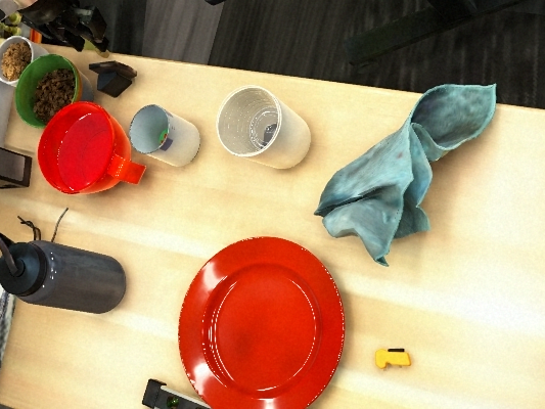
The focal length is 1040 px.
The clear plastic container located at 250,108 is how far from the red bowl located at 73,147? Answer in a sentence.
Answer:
A string stretched from the red bowl located at 73,147 to the clear plastic container located at 250,108 would measure 0.33 m.
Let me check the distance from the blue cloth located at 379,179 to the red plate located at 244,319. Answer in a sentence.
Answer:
The vector from the blue cloth located at 379,179 to the red plate located at 244,319 has a length of 0.30 m.
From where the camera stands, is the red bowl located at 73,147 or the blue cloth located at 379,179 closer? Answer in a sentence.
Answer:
In the depth comparison of the red bowl located at 73,147 and the blue cloth located at 379,179, the closer one is the blue cloth.
